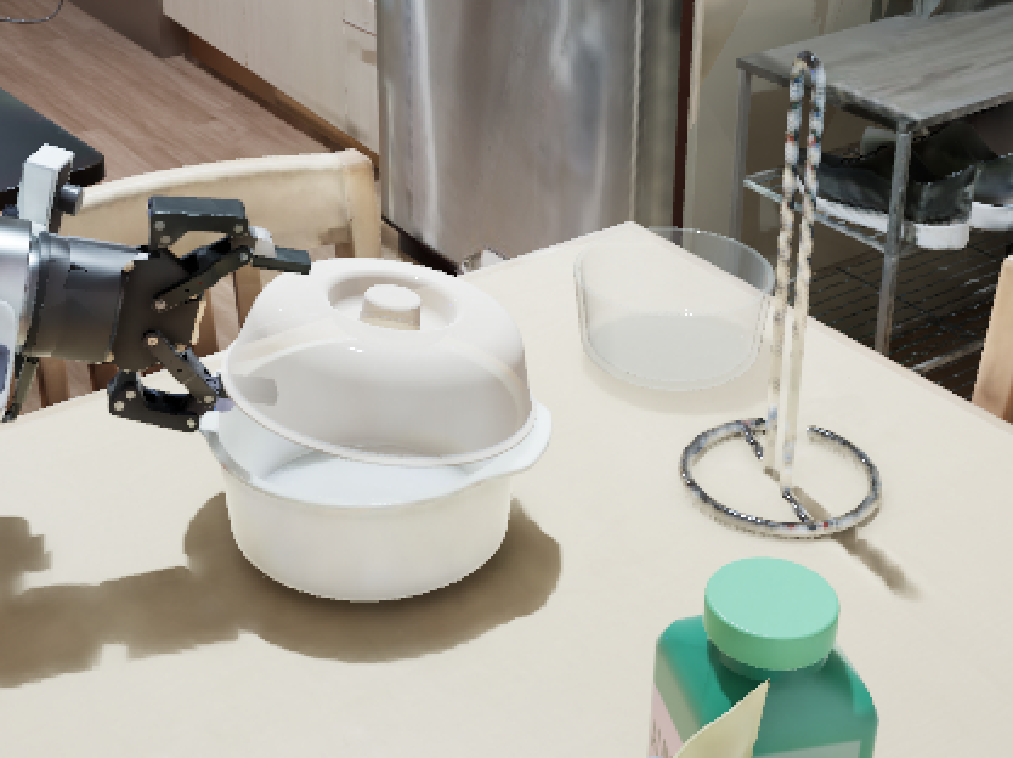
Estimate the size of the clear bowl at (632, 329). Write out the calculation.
Physical size ≈ 14.1 cm
Edges: (578, 309), (767, 309)
Apparent size = 767 - 578 = 189 px
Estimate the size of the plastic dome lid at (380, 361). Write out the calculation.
Physical size ≈ 18.5 cm
Edges: (238, 338), (529, 387)
Apparent size = √((529 - 238)² + (387 - 338)²) = 295 px
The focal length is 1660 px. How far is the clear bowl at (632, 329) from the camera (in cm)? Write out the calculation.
Distance from the camera = focal length × physical size / apparent size = 1660 × 14.1 / 189 = 123.8 cm
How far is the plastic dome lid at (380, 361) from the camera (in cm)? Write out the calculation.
Distance from the camera = focal length × physical size / apparent size = 1660 × 18.5 / 295 = 104.1 cm
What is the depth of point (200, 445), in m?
1.202
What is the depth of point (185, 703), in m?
0.954
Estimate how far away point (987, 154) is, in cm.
234.6
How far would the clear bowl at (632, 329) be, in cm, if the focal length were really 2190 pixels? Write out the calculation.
Distance from the camera = focal length × physical size / apparent size = 2190 × 14.1 / 189 = 163.4 cm
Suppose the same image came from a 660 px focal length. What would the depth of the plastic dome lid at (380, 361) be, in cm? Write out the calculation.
Distance from the camera = focal length × physical size / apparent size = 660 × 18.5 / 295 = 41.4 cm
